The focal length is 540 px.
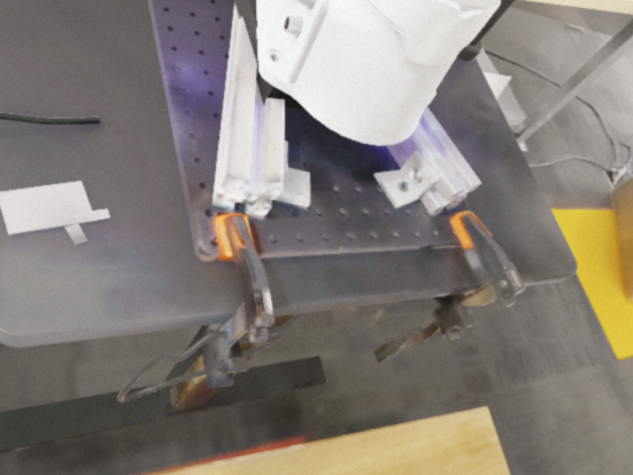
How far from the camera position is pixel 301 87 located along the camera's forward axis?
451 mm

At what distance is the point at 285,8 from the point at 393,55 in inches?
5.60

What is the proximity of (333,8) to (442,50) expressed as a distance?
3.43 inches

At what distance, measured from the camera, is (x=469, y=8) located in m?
0.376

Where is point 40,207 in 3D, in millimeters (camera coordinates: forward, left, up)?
(401, 196, 22)

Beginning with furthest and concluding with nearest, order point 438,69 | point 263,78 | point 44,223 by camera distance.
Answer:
point 263,78, point 438,69, point 44,223

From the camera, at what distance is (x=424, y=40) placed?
0.392m

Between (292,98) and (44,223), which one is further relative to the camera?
(292,98)

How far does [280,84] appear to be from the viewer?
0.455 m

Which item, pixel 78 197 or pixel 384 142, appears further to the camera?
pixel 384 142

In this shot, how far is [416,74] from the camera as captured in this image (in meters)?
0.422

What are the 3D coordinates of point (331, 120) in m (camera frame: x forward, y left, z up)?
(0.456, -0.013, 0.099)

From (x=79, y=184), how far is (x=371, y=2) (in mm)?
255

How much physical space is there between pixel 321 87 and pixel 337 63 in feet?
0.085

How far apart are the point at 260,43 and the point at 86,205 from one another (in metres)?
0.196

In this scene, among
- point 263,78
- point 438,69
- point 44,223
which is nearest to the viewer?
point 44,223

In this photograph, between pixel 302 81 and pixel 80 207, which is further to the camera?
pixel 302 81

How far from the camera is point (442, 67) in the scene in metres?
0.432

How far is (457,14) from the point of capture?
1.223ft

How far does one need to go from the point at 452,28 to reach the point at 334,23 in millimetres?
87

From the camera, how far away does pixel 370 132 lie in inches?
18.19

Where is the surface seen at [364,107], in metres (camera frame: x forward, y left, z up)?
(0.444, -0.040, 0.107)

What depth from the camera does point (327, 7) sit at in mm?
403
